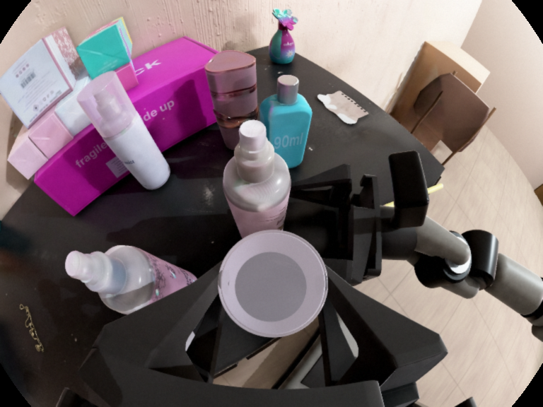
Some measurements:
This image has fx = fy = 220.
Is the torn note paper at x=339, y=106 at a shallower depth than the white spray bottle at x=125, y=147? No.
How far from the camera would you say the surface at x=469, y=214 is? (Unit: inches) In this image, the depth of the surface at x=469, y=214 is roughly 45.7 inches.
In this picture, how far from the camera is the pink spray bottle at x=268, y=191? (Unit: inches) From the viewpoint of this photo, the pink spray bottle at x=268, y=191 is 5.6 inches away.
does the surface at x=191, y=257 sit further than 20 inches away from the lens No.
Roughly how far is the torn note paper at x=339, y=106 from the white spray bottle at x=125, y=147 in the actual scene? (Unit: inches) The distance of the torn note paper at x=339, y=106 from the white spray bottle at x=125, y=147 is about 14.3 inches.
